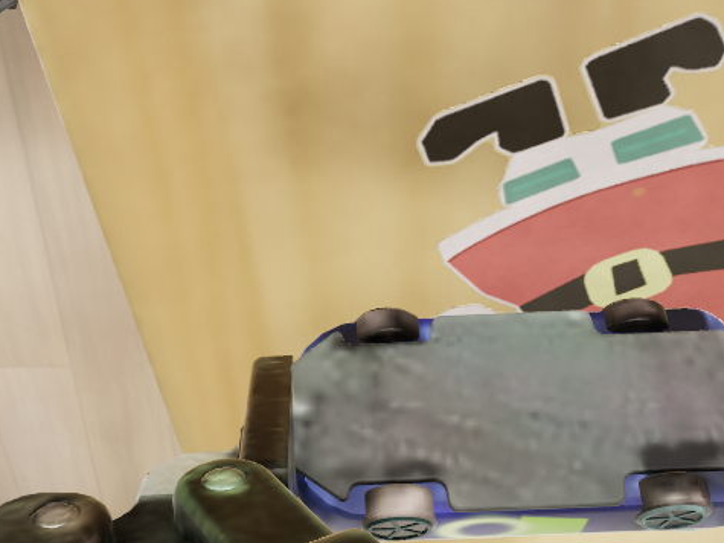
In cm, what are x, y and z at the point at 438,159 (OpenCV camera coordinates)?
(1.2, -1.8, 16.8)

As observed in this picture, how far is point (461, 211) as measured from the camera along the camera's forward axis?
0.584 feet

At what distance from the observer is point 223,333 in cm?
19.7

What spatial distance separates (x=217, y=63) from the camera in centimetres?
15.1

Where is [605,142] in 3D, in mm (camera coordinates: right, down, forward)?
(40, -21, 169)

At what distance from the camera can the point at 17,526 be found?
0.359ft

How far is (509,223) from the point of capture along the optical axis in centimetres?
18.1

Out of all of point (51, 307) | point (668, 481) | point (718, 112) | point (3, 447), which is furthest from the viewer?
point (3, 447)

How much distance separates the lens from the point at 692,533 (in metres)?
0.273

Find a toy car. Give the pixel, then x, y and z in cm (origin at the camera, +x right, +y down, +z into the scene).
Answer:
(384, 455), at (0.3, 2.6, 14.6)

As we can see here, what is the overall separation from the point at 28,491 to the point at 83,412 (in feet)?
0.964

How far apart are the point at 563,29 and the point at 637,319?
4.5 centimetres

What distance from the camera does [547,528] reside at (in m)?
0.148

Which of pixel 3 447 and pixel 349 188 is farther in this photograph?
pixel 3 447

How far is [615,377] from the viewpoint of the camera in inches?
5.99

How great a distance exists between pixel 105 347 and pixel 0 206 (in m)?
0.339

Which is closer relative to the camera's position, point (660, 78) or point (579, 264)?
point (660, 78)

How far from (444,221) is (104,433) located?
5.845 feet
